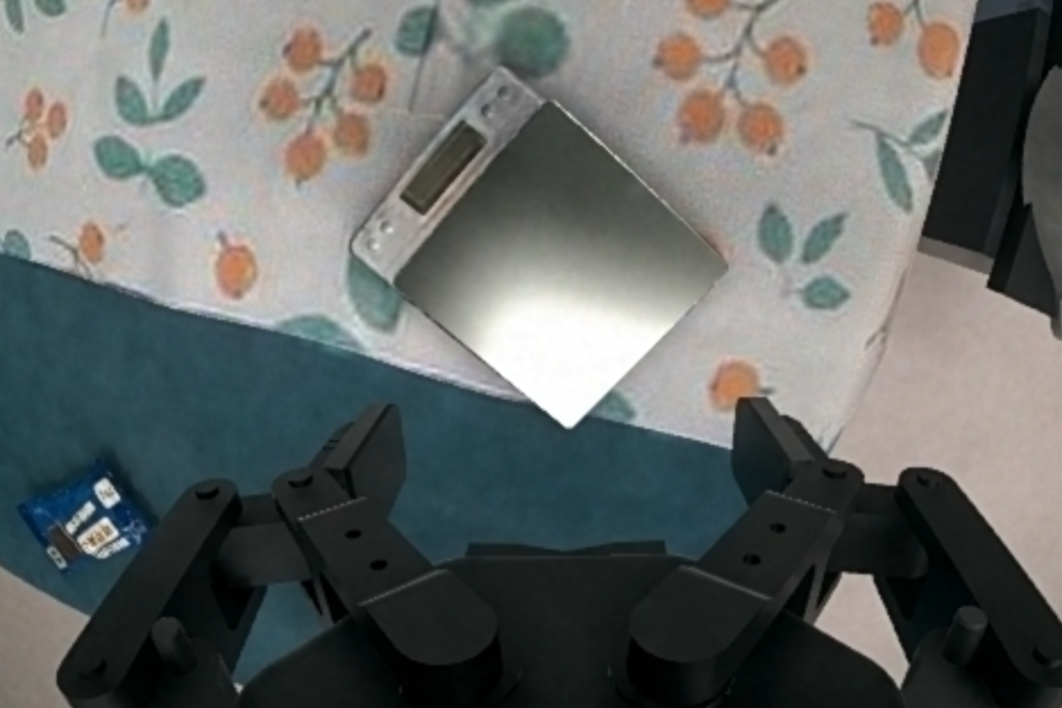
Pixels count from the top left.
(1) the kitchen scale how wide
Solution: 12.4cm.
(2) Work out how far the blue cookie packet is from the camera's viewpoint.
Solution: 26.8cm.
